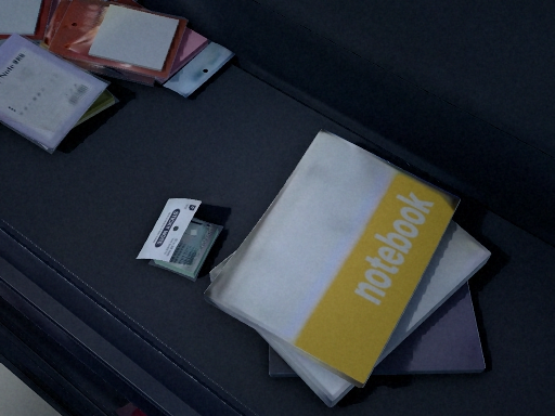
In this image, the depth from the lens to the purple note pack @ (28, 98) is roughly 25.5 inches.
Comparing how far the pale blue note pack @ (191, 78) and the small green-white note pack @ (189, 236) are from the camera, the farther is the pale blue note pack.
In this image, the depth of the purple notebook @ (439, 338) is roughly 21.0 inches.
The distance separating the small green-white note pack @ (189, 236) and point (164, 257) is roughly 1.5 inches.
